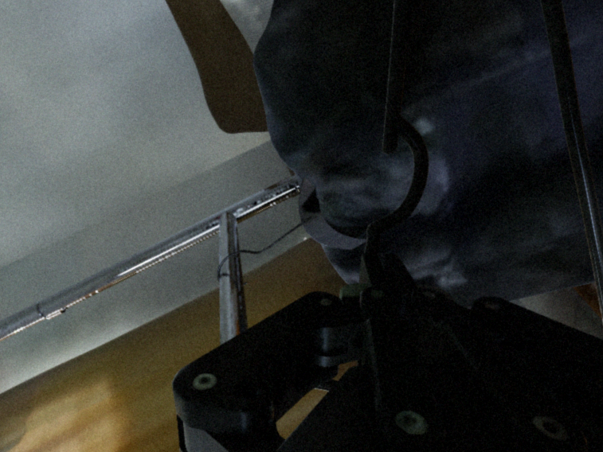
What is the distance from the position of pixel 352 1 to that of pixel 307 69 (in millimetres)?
47

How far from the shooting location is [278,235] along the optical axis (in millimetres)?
1655

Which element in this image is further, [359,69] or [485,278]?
[485,278]

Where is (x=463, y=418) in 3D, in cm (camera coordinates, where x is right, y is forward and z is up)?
(3.4, 7.7, -4.1)

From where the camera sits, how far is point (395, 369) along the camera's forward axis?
8.2 cm

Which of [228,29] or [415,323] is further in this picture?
[228,29]

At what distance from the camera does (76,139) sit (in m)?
1.55

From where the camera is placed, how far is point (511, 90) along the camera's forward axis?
307mm

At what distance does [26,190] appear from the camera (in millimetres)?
1649

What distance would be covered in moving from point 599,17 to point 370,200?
0.659 feet

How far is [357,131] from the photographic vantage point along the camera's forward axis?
0.884 ft

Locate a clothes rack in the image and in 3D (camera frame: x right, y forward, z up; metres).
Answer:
(167, 246), at (-0.168, 0.456, -0.025)

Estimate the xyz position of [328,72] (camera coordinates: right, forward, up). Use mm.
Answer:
(18, 239, 101)

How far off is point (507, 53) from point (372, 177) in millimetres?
132

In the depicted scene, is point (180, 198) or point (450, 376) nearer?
point (450, 376)

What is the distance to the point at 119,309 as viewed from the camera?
165.2 centimetres

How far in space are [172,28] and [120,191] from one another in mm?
870

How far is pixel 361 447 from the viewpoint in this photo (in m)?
0.07
